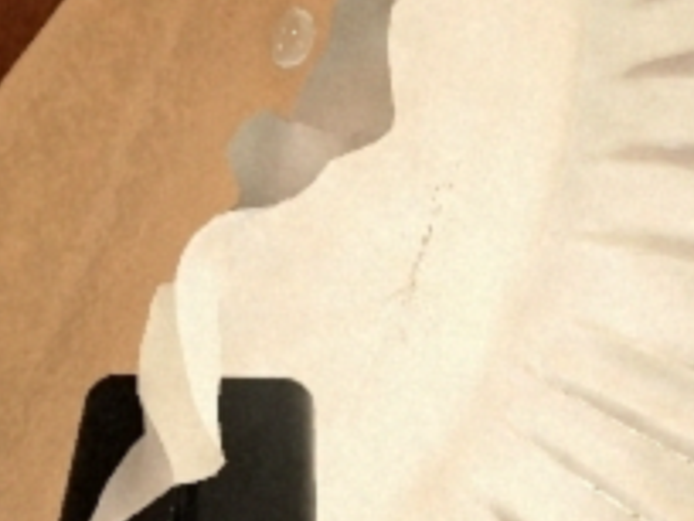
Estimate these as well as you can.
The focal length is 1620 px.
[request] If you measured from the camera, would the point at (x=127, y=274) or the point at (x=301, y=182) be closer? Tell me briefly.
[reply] That would be the point at (x=301, y=182).
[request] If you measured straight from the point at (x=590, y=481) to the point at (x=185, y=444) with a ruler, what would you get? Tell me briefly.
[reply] That's roughly 13.1 cm.
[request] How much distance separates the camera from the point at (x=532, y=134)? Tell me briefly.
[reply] Around 17.9 cm.
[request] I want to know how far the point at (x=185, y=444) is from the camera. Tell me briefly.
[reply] The point at (x=185, y=444) sits about 7.9 cm away.
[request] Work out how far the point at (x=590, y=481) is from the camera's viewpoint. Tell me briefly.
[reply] Roughly 20.3 cm.
